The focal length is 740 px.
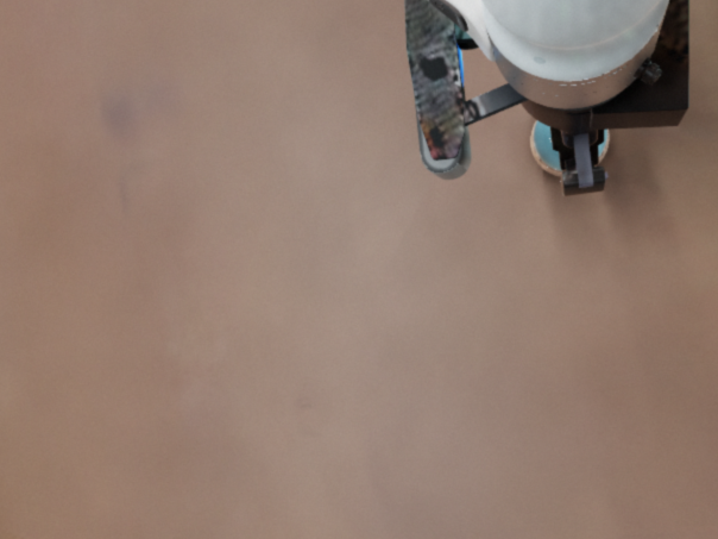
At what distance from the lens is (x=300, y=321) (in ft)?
2.26

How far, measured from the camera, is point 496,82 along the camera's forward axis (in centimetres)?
65.6

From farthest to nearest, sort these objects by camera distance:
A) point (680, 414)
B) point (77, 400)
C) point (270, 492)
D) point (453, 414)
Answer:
point (77, 400)
point (270, 492)
point (453, 414)
point (680, 414)

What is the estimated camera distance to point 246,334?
0.70m

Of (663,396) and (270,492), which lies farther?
(270,492)

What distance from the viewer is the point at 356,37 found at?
0.69 meters

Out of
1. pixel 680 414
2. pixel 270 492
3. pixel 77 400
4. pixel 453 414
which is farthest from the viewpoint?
pixel 77 400

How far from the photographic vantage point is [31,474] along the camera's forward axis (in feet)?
2.48

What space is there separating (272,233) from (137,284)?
0.15 metres

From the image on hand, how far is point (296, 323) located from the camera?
69.0 centimetres

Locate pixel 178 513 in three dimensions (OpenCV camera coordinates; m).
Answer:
(-0.174, 0.236, 0.710)

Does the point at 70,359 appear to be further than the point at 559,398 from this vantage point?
Yes

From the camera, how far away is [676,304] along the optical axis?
0.60 meters

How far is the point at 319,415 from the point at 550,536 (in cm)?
22.9

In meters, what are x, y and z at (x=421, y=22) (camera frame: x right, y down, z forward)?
(0.037, -0.145, 0.438)

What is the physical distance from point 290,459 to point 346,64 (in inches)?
14.64

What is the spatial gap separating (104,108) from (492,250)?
0.42 metres

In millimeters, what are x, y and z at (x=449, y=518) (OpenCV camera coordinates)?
(80, 219, 638)

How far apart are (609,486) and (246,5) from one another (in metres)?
0.55

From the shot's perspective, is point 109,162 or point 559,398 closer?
point 559,398

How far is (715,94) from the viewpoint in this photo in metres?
0.60

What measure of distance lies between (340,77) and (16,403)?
0.47 m

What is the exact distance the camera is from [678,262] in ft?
1.98
